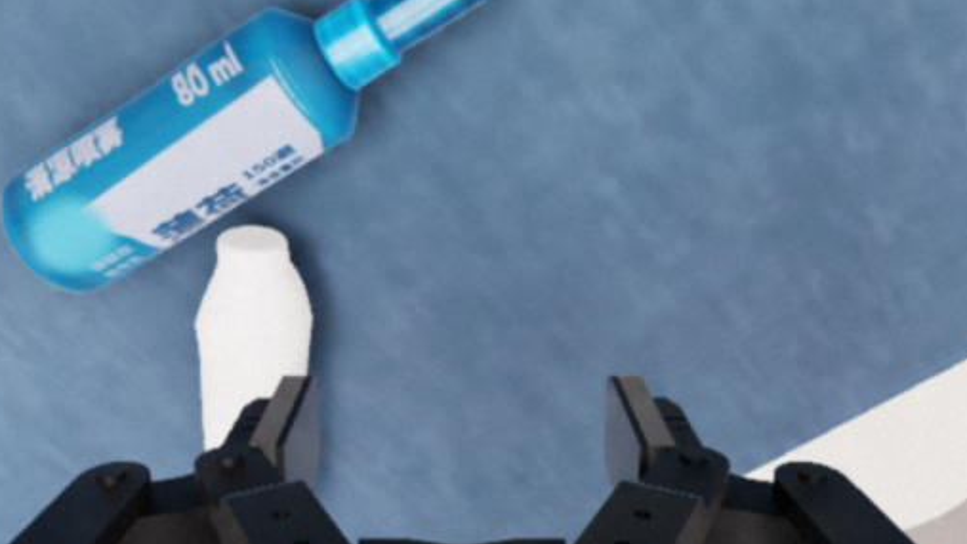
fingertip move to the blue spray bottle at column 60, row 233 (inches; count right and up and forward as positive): [-4.7, 0.9, 3.2]
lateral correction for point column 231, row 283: left
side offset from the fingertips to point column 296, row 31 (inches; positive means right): -1.8
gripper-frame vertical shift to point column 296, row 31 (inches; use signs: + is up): 3.2
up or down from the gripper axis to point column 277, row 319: down
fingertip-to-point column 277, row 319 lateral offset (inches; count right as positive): -2.4
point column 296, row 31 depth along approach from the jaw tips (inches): 3.2
